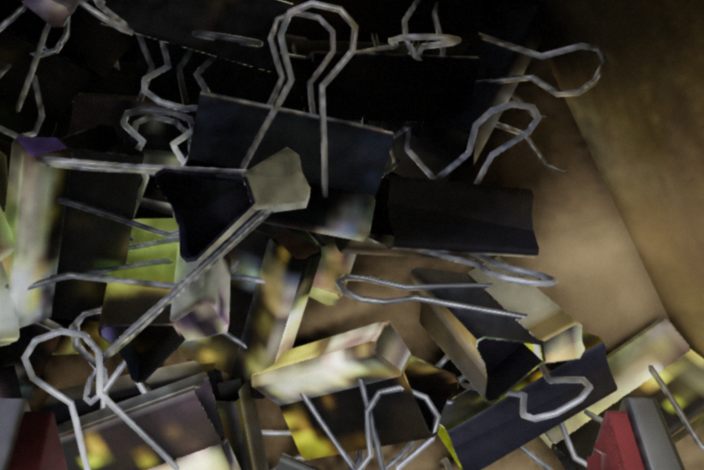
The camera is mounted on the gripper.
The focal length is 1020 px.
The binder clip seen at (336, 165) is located 10.7 cm from the end effector's fingertips.
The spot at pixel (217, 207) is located 7.4 cm from the end effector's fingertips.
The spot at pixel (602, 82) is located 15.7 cm from the end effector's fingertips.
